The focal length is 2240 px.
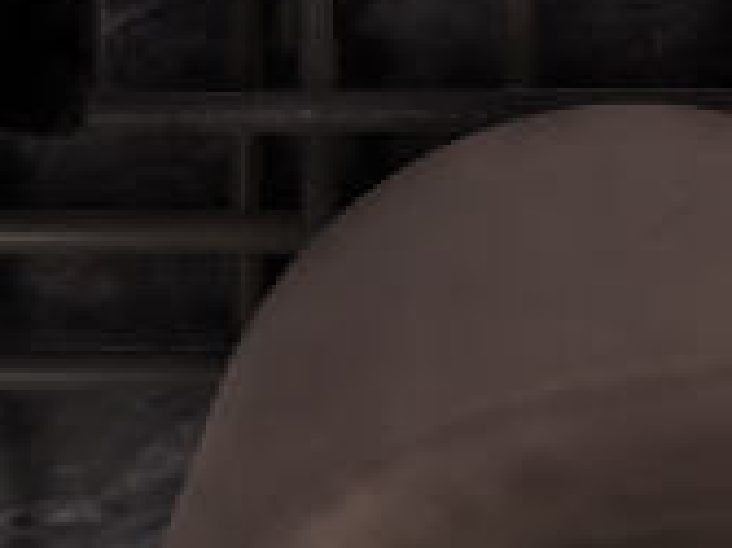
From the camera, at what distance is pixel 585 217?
139 millimetres

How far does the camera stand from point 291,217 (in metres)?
0.236

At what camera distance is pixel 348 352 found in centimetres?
12.7

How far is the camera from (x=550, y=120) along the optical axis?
0.210 m

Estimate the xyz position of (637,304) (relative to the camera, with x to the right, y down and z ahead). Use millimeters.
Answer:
(13, 1, 107)

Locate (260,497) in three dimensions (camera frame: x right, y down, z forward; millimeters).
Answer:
(-5, 10, 105)

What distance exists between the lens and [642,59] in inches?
9.49

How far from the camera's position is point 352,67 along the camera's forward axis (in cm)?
24.4

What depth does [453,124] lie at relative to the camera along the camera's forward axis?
231 millimetres

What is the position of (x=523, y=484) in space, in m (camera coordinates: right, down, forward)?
(0.006, 0.009, 0.091)

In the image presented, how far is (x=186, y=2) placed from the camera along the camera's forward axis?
0.245 metres

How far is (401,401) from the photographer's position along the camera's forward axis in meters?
0.103

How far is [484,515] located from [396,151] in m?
0.155
